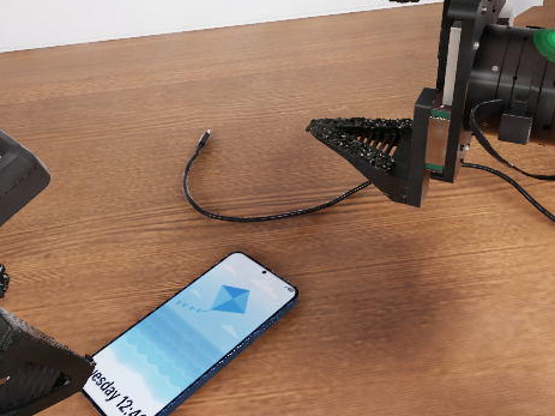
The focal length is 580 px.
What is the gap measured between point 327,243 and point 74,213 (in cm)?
23.7

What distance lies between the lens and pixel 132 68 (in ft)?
2.447

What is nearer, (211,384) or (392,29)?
(211,384)

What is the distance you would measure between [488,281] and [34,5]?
675 millimetres

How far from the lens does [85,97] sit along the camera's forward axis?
0.700m

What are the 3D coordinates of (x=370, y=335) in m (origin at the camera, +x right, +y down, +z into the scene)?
(0.066, 0.090, 0.407)

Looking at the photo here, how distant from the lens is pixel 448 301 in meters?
0.423

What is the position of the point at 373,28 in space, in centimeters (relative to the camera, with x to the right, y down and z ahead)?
(12.9, -24.2, 77.8)

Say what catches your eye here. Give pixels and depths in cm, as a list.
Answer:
- phone [134, 383]: 38.5 cm
- black charging cable [356, 190]: 52.2 cm

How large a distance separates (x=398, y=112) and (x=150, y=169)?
26.8 cm

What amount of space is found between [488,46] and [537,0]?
9.6 centimetres

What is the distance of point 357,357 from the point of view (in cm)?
39.4

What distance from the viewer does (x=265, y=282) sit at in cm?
44.1

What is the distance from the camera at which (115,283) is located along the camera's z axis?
468 millimetres

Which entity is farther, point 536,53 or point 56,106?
point 56,106

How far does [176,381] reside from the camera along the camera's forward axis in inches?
15.04

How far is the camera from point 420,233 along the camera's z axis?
47.9 cm

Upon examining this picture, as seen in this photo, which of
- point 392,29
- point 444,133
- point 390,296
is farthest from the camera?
point 392,29
